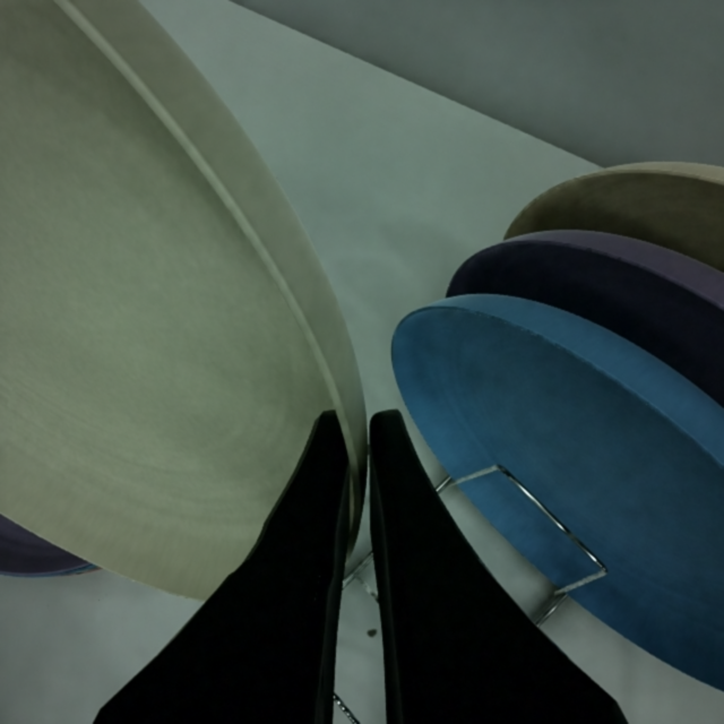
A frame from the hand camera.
* **the plate rack @ [545, 611] camera range (inches):** 12.9
* **the spot at [33, 339] z-depth (inches):** 6.8
* **viewer distance to the spot at [421, 497] (inches):** 3.6
